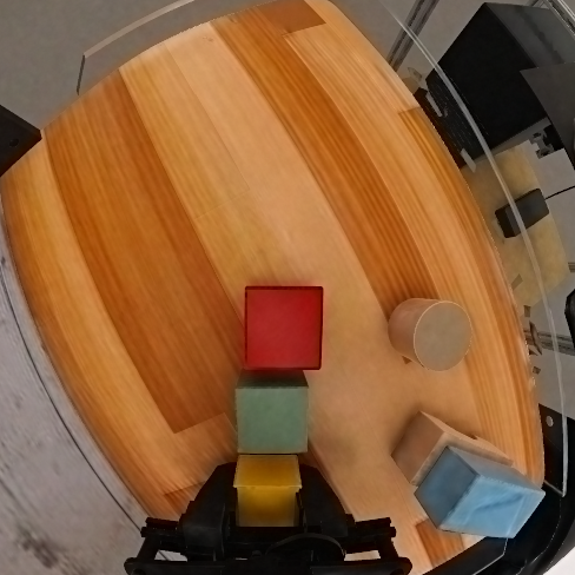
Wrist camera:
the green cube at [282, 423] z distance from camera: 4.5 in
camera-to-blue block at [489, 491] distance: 3.5 in
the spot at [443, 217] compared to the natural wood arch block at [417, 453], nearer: the natural wood arch block at [417, 453]
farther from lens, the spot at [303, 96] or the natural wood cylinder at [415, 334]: the spot at [303, 96]
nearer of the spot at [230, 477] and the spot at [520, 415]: the spot at [230, 477]
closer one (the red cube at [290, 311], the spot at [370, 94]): the red cube at [290, 311]
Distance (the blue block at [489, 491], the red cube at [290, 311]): 4.4 in
